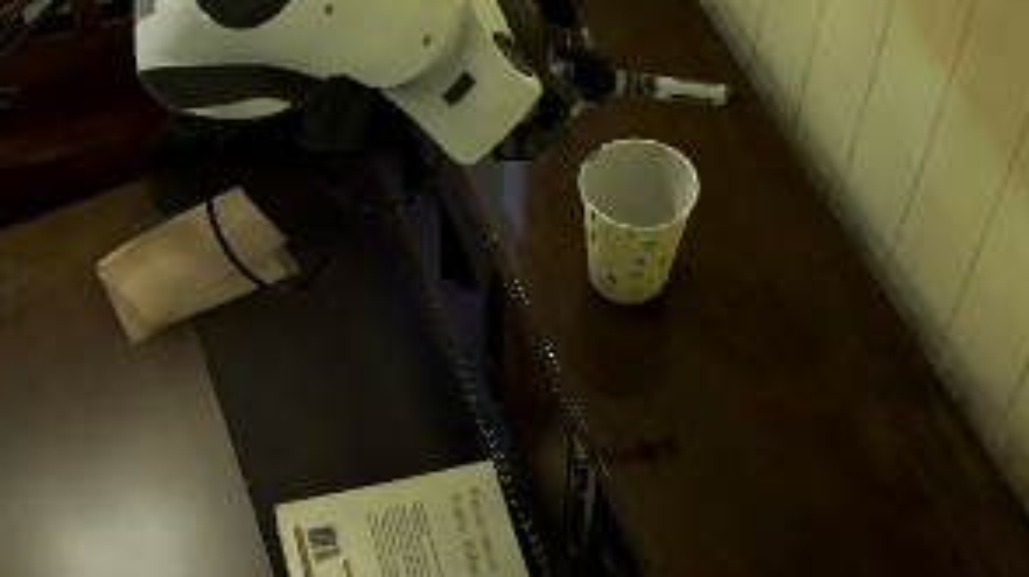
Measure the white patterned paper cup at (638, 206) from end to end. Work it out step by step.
Real span ≈ 12.9 cm
Edge pixels: (638, 139), (638, 304)
Span in pixels = 304 - 139 = 165 px
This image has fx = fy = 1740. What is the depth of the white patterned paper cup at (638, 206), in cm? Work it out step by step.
Depth = focal length * real span / span in pixels = 1740 * 12.9 / 165 = 136.0 cm
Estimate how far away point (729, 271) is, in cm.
137.7
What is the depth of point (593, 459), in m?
1.286
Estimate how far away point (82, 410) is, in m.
1.669
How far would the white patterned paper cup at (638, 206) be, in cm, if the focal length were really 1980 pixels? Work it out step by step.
Depth = focal length * real span / span in pixels = 1980 * 12.9 / 165 = 154.8 cm
